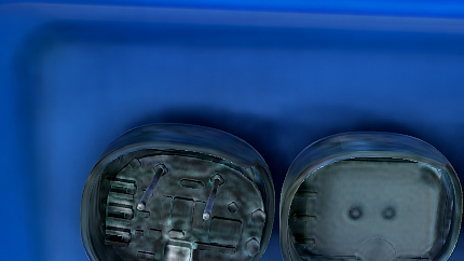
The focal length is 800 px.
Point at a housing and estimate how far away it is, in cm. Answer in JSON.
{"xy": [363, 217], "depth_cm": 12.4}
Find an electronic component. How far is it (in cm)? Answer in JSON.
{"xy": [187, 230], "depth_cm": 12.2}
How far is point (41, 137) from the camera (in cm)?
12.3
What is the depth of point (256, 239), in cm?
12.3
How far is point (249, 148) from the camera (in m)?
0.12
